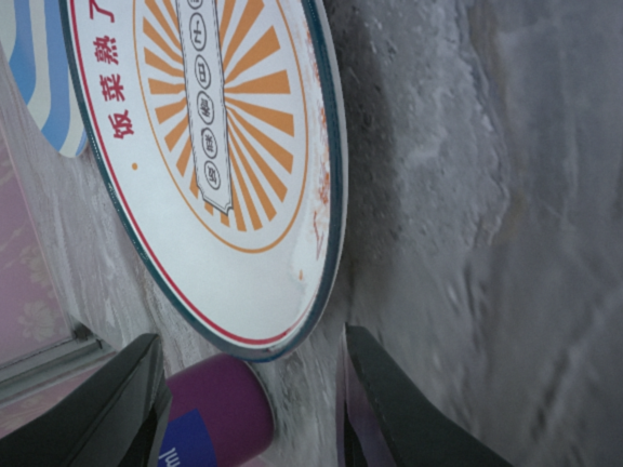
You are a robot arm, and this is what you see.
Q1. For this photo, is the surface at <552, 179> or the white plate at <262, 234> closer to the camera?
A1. The surface at <552, 179>

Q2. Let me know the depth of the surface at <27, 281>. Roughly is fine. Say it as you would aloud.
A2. Sixty-eight centimetres

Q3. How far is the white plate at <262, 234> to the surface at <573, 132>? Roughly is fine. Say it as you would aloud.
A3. Thirteen centimetres

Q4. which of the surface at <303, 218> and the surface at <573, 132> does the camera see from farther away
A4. The surface at <303, 218>

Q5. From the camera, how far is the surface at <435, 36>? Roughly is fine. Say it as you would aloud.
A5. Fourteen centimetres

